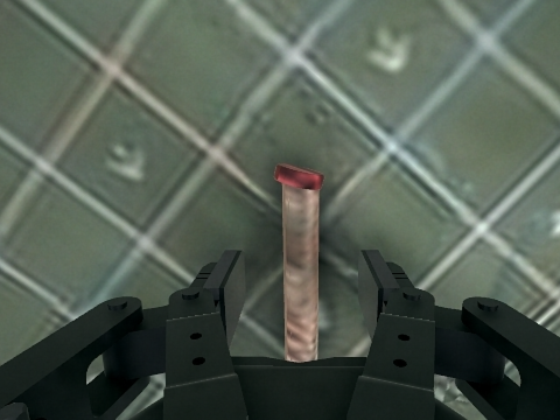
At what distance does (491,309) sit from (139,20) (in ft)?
0.487

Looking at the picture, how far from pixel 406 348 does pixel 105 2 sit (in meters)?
0.150

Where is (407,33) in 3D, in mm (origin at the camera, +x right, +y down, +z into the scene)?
(46, -64, 143)

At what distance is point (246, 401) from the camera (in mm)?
73

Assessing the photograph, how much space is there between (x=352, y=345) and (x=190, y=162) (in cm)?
10.4

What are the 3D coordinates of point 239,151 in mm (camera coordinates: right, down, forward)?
(-16, -23, 156)

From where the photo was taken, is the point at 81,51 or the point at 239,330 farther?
the point at 239,330

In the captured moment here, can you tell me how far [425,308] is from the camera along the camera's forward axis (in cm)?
10.3

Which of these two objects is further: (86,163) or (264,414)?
(86,163)

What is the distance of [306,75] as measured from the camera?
148mm

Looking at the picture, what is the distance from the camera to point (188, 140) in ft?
0.512

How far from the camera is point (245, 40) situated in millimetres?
146

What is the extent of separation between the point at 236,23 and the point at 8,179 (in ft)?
0.360

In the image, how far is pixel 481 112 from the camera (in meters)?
0.148

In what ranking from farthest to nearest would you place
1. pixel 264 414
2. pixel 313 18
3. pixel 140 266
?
pixel 140 266 → pixel 313 18 → pixel 264 414

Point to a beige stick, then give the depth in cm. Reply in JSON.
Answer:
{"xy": [299, 180], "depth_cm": 13.9}

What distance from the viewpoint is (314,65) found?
147 millimetres

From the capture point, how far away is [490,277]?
0.164 meters
